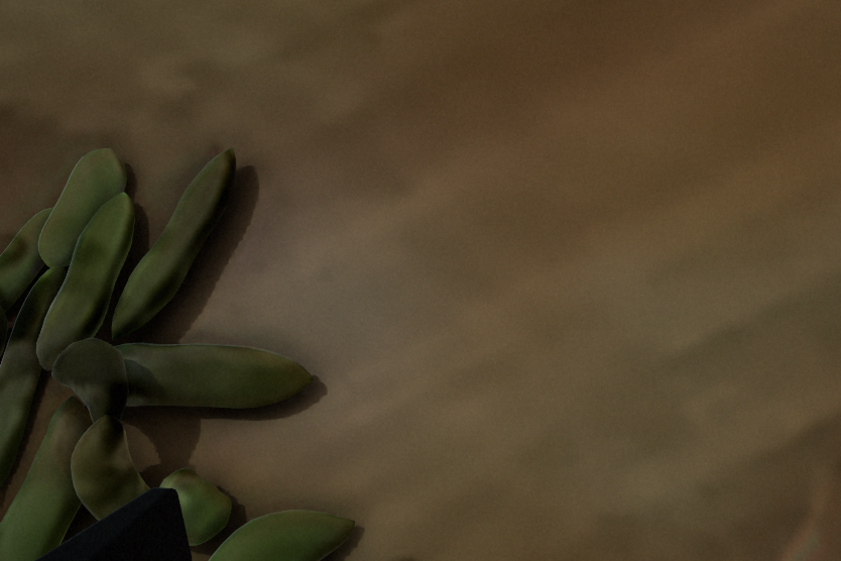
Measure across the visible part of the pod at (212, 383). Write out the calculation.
Real span ≈ 1.3 cm
Edge pixels: (212, 406), (214, 344)
Apparent span = √((214 - 212)² + (406 - 344)²) = 62 px
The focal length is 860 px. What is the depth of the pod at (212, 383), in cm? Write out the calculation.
Depth = focal length × real span / apparent span = 860 × 1.3 / 62 = 18.0 cm
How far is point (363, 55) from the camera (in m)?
0.210
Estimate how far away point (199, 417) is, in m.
0.178
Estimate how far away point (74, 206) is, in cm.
19.6
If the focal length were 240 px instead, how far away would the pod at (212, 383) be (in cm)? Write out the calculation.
Depth = focal length × real span / apparent span = 240 × 1.3 / 62 = 5.0 cm
